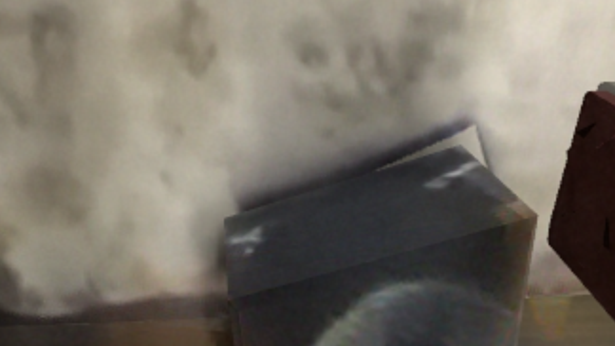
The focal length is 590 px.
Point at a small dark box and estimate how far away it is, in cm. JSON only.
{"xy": [441, 305], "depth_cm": 9.8}
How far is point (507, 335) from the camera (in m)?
0.101
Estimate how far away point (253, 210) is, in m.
0.123
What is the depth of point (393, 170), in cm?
12.0
